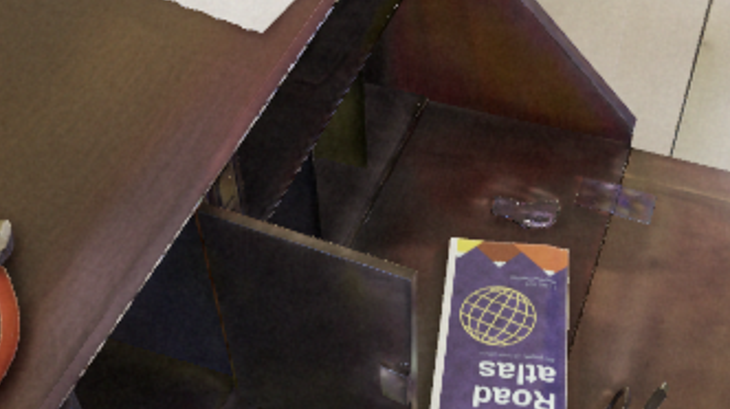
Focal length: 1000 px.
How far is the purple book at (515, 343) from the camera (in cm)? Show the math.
Real span ~ 10.4 cm
Endpoints: (439, 338), (567, 347)
Span in pixels = sqrt((567 - 439)**2 + (347 - 338)**2) = 128 px
Depth = focal length * real span / span in pixels = 1000 * 10.4 / 128 = 81.2 cm
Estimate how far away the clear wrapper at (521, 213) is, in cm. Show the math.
Real span ~ 6.4 cm
Endpoints: (490, 211), (558, 216)
Span in pixels = sqrt((558 - 490)**2 + (216 - 211)**2) = 68 px
Depth = focal length * real span / span in pixels = 1000 * 6.4 / 68 = 94.1 cm
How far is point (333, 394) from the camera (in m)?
0.741
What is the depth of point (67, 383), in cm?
53.2
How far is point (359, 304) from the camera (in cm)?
64.3
